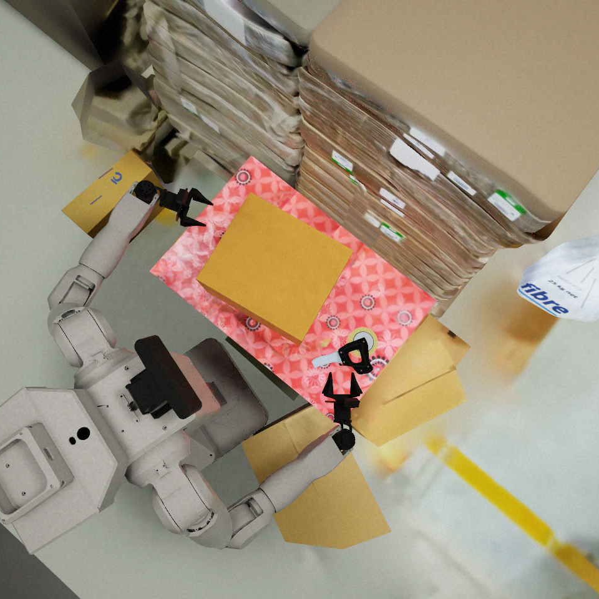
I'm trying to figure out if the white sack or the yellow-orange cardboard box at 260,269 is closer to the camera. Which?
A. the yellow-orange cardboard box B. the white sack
A
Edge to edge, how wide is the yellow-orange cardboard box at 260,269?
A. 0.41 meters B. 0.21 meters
A
